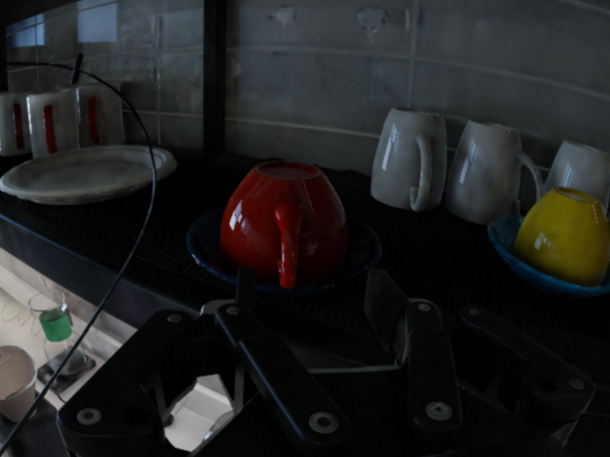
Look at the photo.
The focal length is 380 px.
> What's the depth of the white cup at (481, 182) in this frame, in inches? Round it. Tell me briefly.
The distance from the camera to the white cup at (481, 182) is 14 inches.
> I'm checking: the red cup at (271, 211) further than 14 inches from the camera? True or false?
False
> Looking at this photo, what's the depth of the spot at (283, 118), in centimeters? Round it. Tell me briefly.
Measured from the camera, the spot at (283, 118) is 51 centimeters away.
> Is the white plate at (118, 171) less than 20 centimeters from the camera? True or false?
False
